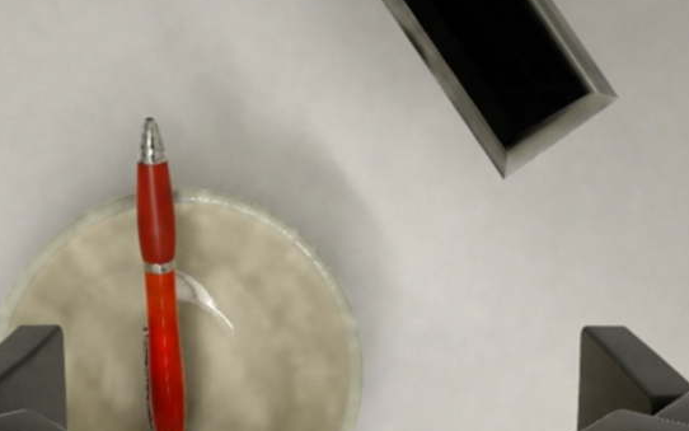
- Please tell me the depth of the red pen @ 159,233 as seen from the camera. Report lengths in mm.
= 338
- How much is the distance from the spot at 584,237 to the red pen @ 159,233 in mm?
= 207
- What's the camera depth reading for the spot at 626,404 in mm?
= 139
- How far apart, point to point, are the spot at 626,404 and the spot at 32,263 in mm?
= 243
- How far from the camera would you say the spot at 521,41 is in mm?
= 488
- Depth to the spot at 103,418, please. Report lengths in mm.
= 382
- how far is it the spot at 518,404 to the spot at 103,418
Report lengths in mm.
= 177
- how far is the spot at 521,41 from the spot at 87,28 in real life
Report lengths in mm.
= 211
